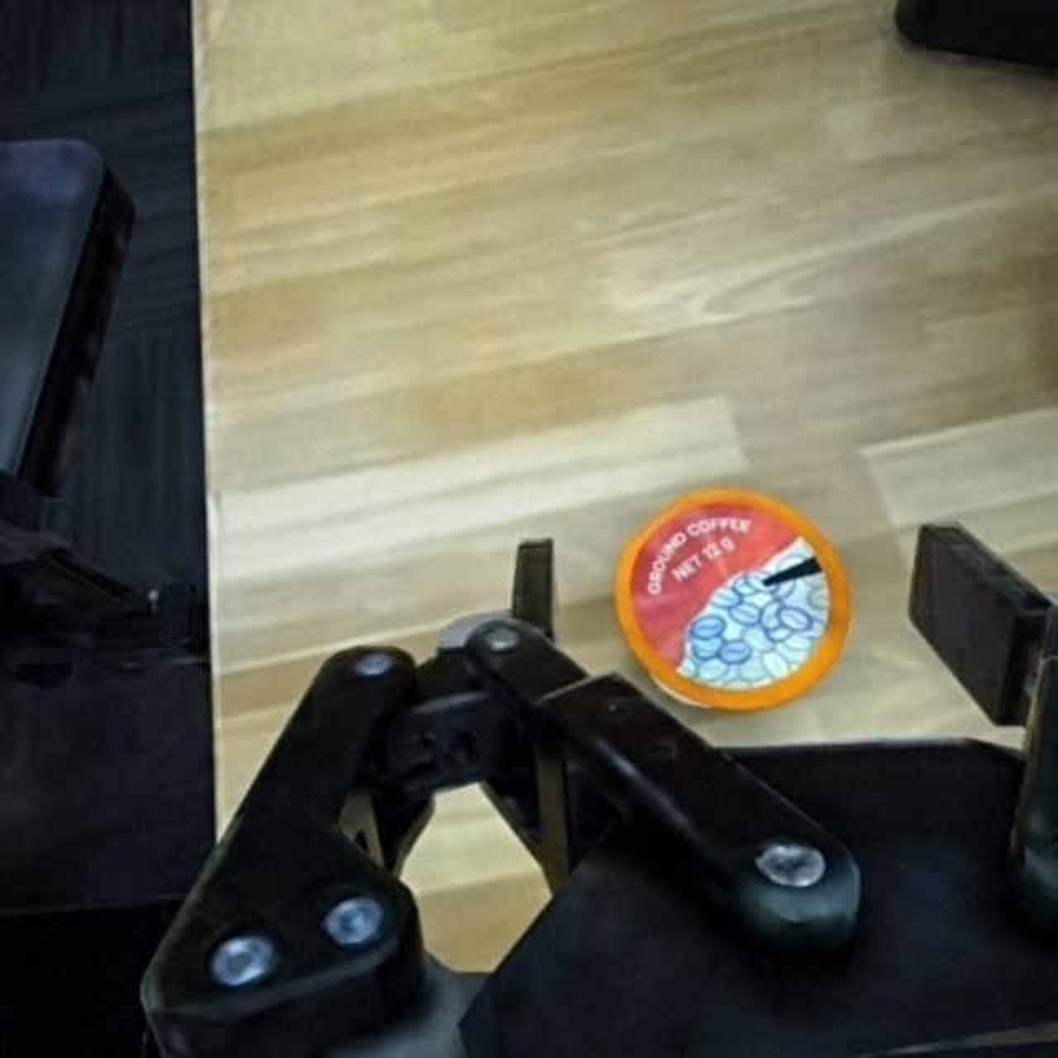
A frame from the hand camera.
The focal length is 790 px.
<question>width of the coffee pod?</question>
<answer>approximately 5.1 cm</answer>
